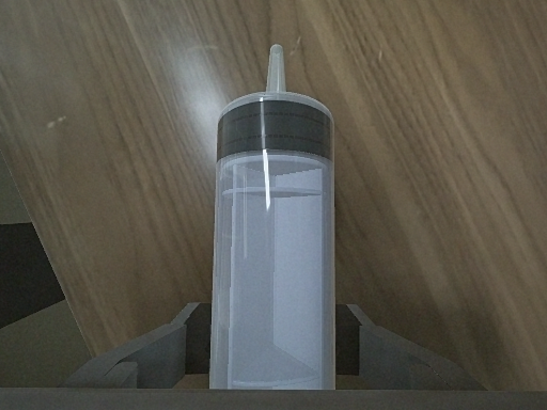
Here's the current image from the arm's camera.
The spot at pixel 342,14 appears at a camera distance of 11 cm.
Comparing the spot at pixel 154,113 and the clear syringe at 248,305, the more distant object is the spot at pixel 154,113.
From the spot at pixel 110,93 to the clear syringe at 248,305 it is 15 cm.
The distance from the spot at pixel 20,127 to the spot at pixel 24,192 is 4 cm.
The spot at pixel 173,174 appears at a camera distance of 11 cm.
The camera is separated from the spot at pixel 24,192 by 11 cm.
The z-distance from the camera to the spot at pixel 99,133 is 11 cm.
